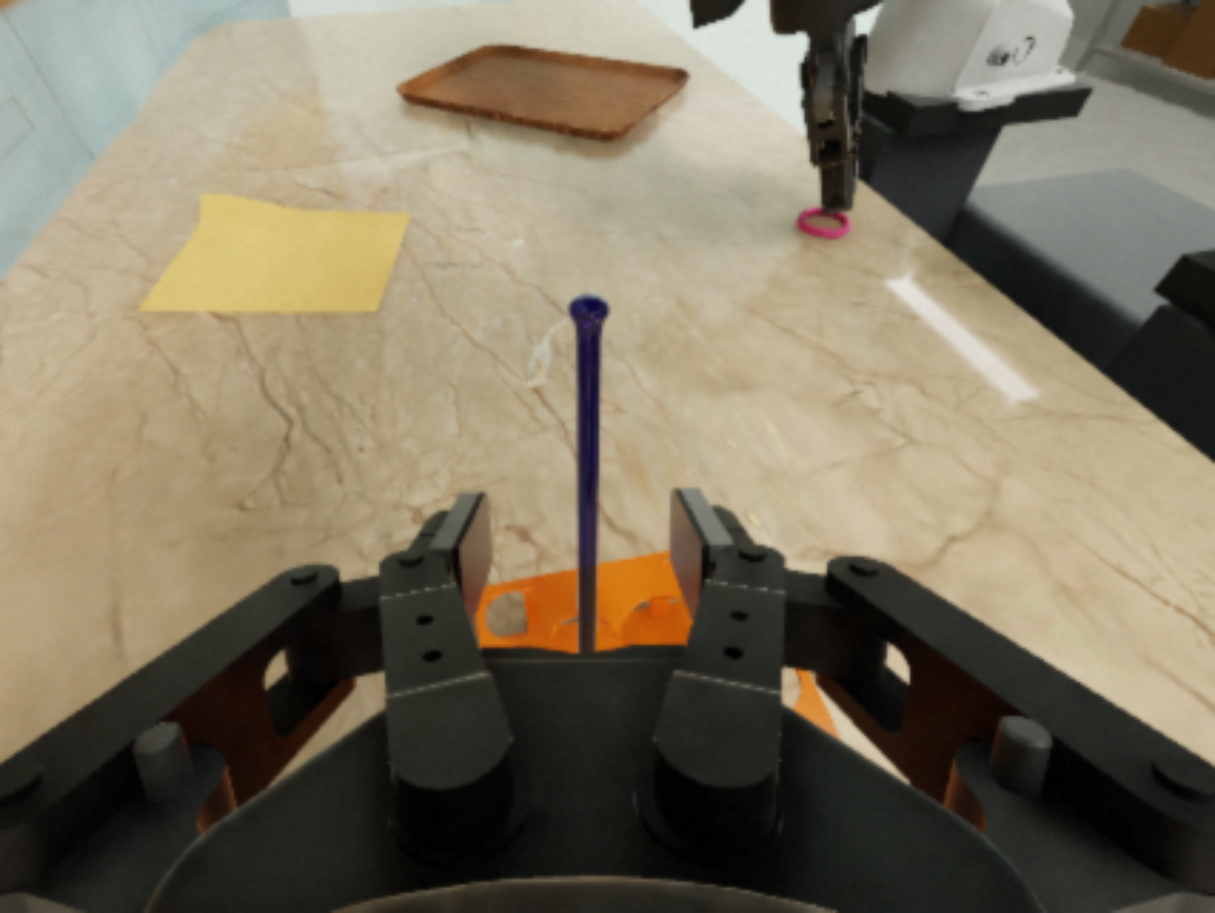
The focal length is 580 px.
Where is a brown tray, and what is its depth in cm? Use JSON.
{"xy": [603, 112], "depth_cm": 63.3}
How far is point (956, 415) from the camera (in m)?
0.33
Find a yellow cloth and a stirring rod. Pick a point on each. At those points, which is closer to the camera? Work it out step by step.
Yellow cloth: pixel (221, 261), depth ≈ 44.4 cm
Stirring rod: pixel (597, 312), depth ≈ 13.6 cm
Depths: 13.6 < 44.4
Closer to the camera: stirring rod
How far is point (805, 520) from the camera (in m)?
0.28
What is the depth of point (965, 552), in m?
0.27
